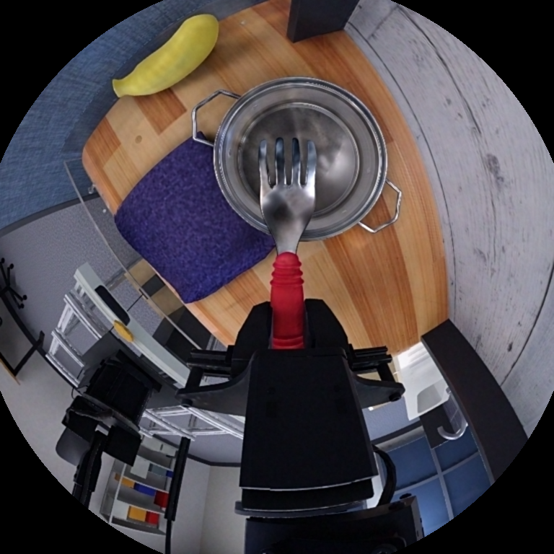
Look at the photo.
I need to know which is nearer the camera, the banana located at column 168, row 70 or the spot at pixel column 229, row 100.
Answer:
the banana located at column 168, row 70
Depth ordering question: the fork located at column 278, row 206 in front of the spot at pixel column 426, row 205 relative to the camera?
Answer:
yep
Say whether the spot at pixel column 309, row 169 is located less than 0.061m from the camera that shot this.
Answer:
nope
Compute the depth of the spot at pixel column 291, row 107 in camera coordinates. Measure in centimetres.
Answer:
10.6cm
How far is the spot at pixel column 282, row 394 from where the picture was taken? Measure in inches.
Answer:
1.7in
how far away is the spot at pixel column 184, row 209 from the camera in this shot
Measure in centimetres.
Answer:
13.3cm
